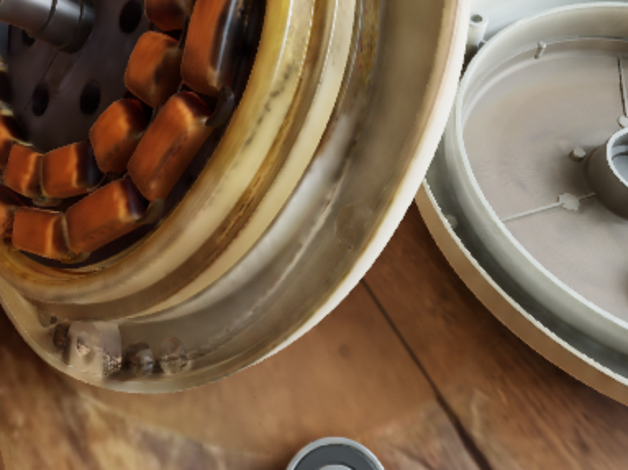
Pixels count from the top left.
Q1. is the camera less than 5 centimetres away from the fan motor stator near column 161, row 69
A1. no

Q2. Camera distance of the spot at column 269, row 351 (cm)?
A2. roughly 10.6 centimetres

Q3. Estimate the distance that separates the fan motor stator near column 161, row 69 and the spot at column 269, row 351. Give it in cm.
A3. roughly 6.4 centimetres

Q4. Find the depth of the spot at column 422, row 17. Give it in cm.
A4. roughly 9.5 centimetres

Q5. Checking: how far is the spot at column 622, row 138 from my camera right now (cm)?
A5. roughly 19.3 centimetres

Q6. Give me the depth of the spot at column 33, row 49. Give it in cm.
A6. roughly 13.5 centimetres

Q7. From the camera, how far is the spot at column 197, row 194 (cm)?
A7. roughly 9.4 centimetres

